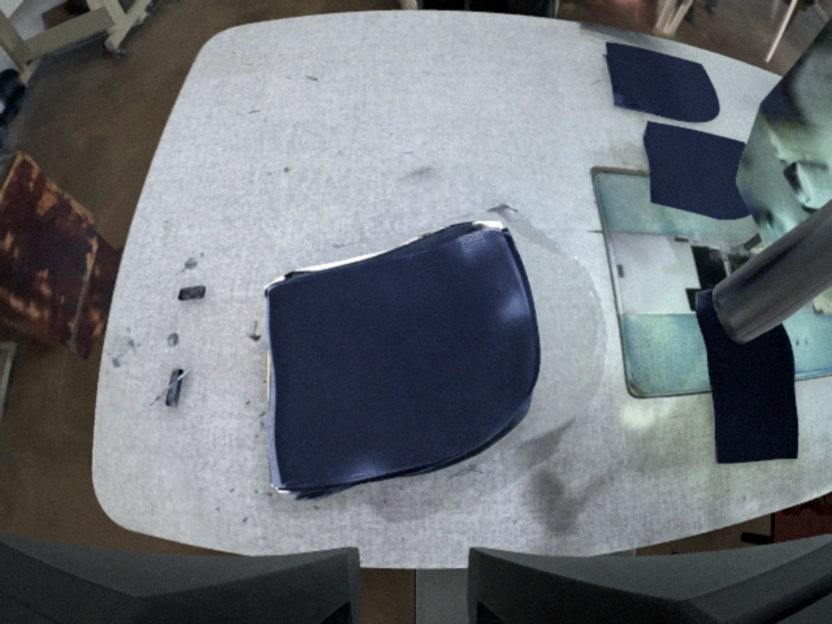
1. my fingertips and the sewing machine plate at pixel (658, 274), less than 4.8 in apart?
nope
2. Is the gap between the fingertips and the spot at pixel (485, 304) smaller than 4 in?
nope
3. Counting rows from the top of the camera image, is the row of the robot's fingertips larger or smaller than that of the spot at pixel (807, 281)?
The row number is larger for the robot's fingertips.
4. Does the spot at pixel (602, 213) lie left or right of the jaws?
right
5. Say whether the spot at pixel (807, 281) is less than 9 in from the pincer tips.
yep
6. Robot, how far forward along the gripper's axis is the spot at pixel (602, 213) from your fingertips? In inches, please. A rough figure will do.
The spot at pixel (602, 213): 8 in.
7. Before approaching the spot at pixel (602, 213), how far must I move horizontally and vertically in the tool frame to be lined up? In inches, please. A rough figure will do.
It's 6 in right and 6 in up in the gripper's frame.
